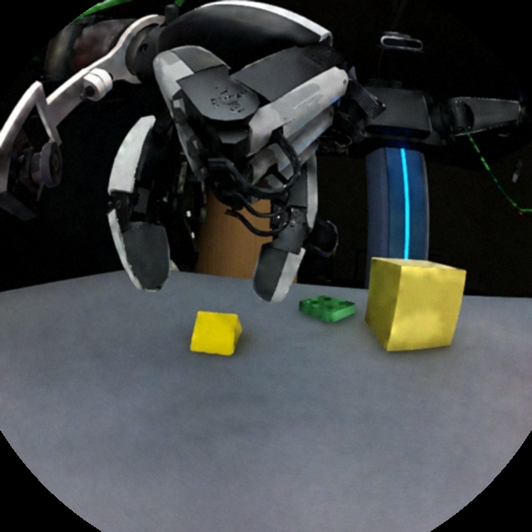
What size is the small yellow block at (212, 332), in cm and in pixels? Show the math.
Actual size ≈ 3.1 cm
Endpoints: (193, 330), (239, 335)
Apparent size = √((239 - 193)² + (335 - 330)²) = 46 px
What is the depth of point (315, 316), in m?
0.19
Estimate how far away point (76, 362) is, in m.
0.08
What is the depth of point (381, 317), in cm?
13.9
